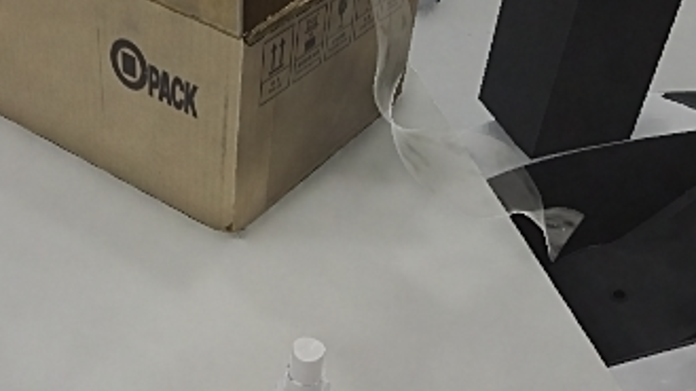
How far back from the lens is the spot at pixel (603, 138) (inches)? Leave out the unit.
48.9
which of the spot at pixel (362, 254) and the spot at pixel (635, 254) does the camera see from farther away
spot at pixel (635, 254)
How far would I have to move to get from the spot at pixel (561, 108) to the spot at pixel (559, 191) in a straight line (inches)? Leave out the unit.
4.3
